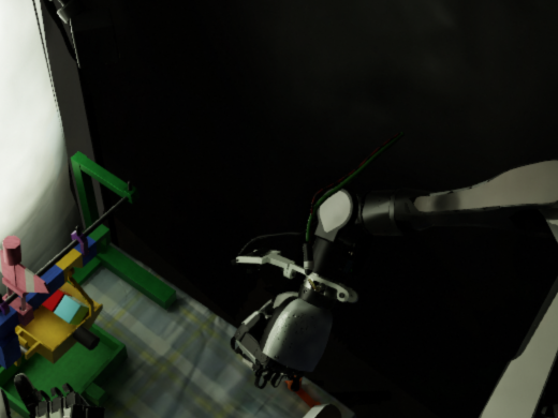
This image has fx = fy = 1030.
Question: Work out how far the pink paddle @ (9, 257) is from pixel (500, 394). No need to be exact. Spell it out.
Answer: two feet

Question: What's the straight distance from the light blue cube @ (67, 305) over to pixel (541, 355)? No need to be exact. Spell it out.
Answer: two feet

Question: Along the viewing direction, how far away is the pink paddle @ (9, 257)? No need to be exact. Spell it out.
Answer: four feet

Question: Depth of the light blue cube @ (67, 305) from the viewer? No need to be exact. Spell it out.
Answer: four feet

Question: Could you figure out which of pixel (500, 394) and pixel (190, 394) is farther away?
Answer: pixel (190, 394)

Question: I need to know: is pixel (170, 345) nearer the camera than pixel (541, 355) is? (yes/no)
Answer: no

